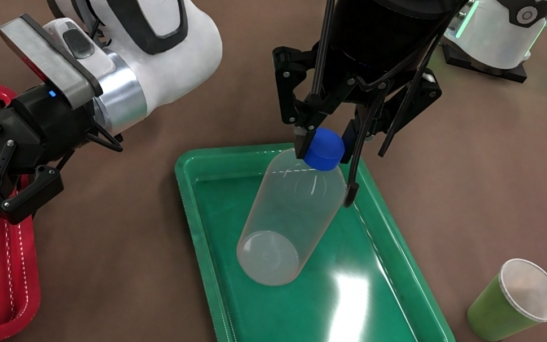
The straight-line distance between the spot at (489, 75) and the green cup at (491, 314) is 57.4 cm.
The straight-line distance between the clear plastic bottle at (286, 217) and the spot at (129, 87) is 21.6 cm.
The straight-line distance between the spot at (532, 297) and the spot at (11, 267) is 57.9 cm.
The straight-line distance between the spot at (343, 114) and the spot at (342, 52) is 45.2 cm.
From where the picture was taken, the spot at (532, 297) is about 60.0 cm away.
Out of the clear plastic bottle at (286, 217) and the green cup at (491, 314), the one further from the camera is the green cup.
